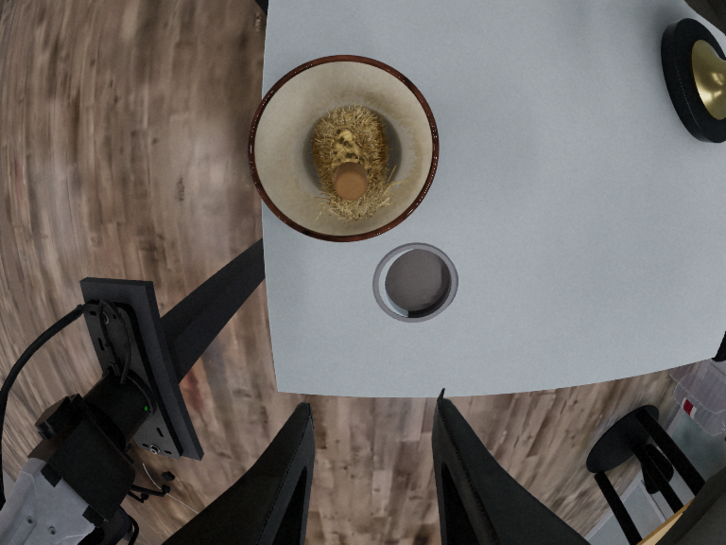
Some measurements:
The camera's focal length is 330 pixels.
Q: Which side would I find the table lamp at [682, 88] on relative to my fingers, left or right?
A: Compared with the jaws, the table lamp at [682, 88] is off to the right.
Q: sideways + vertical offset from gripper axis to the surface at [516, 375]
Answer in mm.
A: To center the surface at [516, 375] on the tool axis, the gripper moves 134 millimeters to the right and 125 millimeters down.
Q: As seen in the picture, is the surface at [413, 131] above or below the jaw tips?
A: The surface at [413, 131] appears above the jaw tips in the picture.
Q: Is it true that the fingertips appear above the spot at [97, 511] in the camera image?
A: Yes.
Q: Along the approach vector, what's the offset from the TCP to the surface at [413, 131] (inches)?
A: Depth-wise, along the approach, the surface at [413, 131] lies in front of the fingers by 4.0 inches.
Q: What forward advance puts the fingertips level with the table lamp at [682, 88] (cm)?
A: Along the gripper's pointing direction, the table lamp at [682, 88] lies ahead of the fingertips by 15.9 centimeters.
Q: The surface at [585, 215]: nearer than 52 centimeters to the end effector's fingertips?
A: Yes
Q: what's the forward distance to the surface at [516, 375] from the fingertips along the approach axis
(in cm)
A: The along-axis distance from the fingertips to the surface at [516, 375] works out to 13.0 centimeters.
